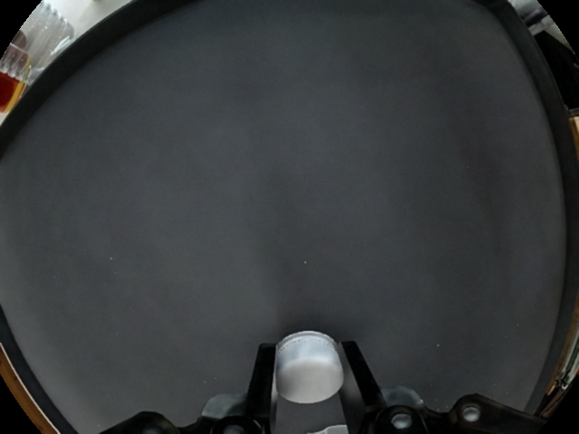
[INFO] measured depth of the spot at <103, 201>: 8.7 cm
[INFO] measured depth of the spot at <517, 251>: 9.6 cm
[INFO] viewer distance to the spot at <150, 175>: 8.8 cm
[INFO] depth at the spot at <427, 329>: 9.5 cm
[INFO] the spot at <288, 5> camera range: 8.7 cm
